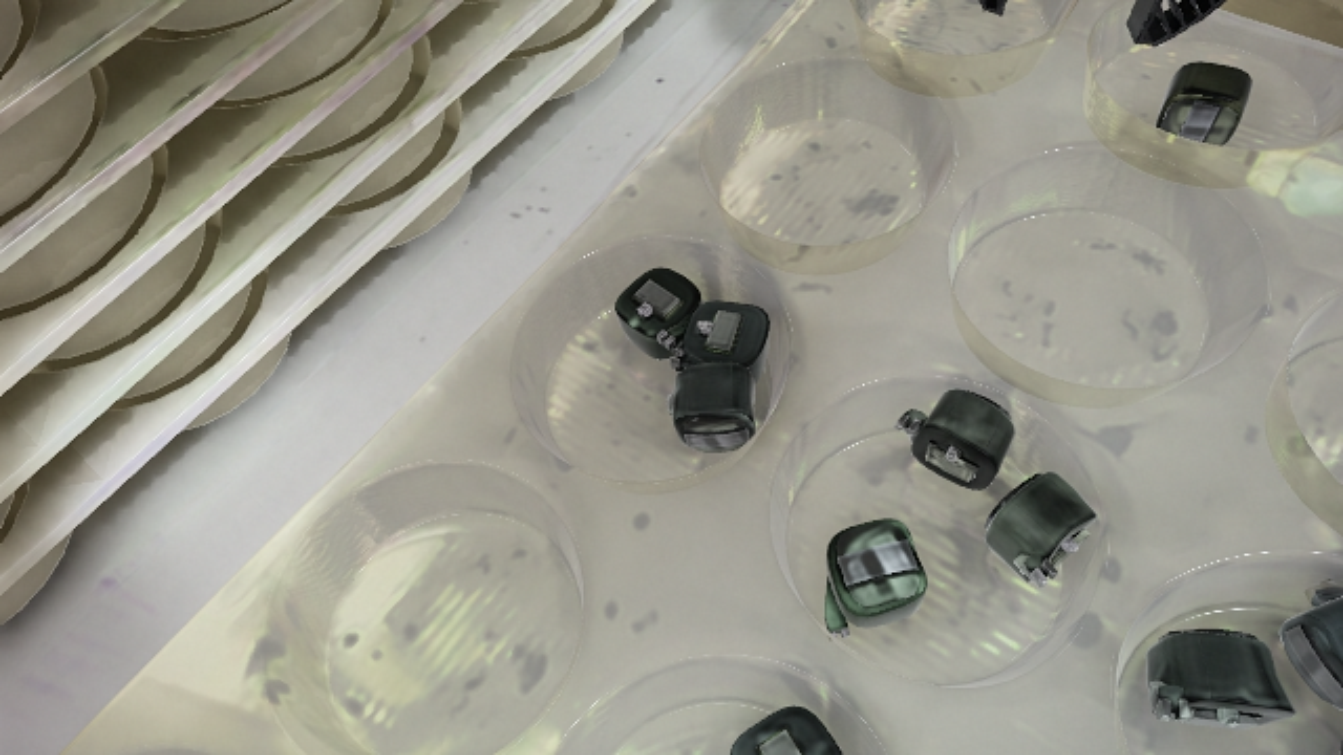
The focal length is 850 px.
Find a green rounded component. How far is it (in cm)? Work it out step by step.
Pixel: (882, 594)
Edge pixels: (852, 526), (884, 624)
Size in pixels = √((884 - 852)² + (624 - 526)²) = 103 px
True size ≈ 3.1 cm
Distance from the camera = focal length × true size / size in pixels = 850 × 3.1 / 103 = 25.6 cm
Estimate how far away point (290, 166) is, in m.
0.344
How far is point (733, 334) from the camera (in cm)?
31.4
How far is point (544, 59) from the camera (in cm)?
40.5
